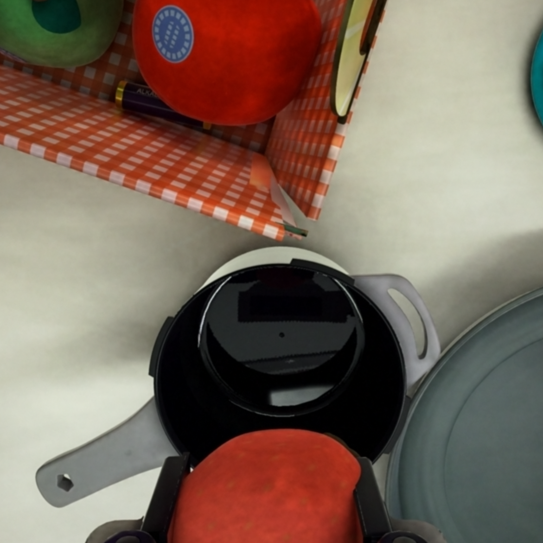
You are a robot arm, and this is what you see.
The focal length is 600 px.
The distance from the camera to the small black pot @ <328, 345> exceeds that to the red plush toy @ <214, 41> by 109 mm.
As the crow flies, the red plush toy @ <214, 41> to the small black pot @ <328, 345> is 181 mm.
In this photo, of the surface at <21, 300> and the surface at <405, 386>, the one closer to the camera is the surface at <405, 386>.
